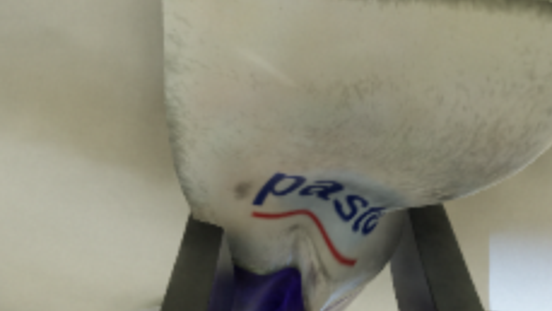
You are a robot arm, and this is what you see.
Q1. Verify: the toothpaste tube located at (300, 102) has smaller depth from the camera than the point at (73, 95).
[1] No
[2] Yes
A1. [2]

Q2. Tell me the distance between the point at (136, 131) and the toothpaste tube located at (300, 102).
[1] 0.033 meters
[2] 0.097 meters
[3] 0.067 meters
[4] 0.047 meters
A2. [4]

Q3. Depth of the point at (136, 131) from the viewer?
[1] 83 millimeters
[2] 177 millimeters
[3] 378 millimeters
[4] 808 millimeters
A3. [1]

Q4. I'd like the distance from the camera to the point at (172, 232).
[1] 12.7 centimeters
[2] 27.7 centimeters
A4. [1]

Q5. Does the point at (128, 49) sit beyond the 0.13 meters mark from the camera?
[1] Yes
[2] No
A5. [2]

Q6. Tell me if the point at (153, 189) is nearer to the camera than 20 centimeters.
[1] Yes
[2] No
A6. [1]

